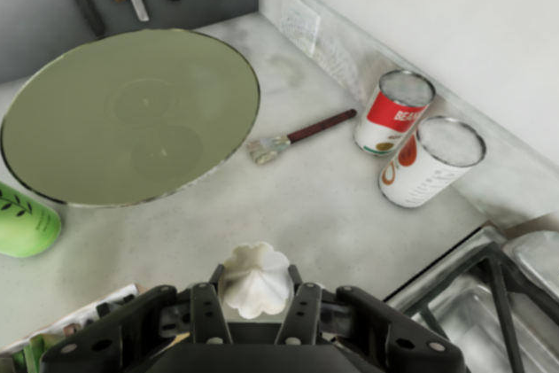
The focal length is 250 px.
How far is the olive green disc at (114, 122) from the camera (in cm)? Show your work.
Physical size ≈ 29.6 cm
Endpoints: (0, 151), (259, 86)
Apparent size = √((259 - 0)² + (151 - 86)²) = 267 px
Distance = focal length · physical size / apparent size = 250 · 29.6 / 267 = 27.7 cm
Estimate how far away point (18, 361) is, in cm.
16.2
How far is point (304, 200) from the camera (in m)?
0.367
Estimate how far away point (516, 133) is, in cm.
30.0
